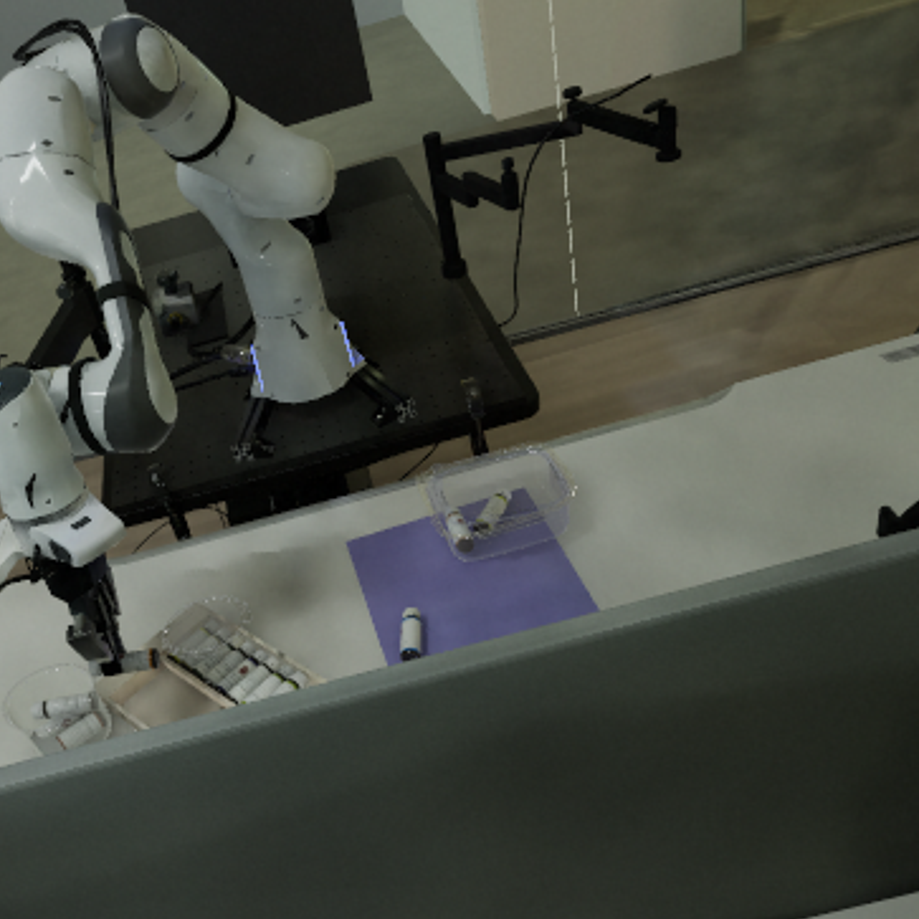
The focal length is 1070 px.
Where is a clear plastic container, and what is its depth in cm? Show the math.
Pixel: (487, 492)
Endpoints: (430, 518), (574, 482)
Size in the image = sqrt((574 - 430)^2 + (518 - 482)^2) = 148 px
Physical size ≈ 18.8 cm
Distance from the camera = focal length * physical size / size in the image = 1070 * 18.8 / 148 = 135.9 cm
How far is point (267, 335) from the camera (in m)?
1.614
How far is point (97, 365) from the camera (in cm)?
109.2
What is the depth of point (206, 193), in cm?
150.0
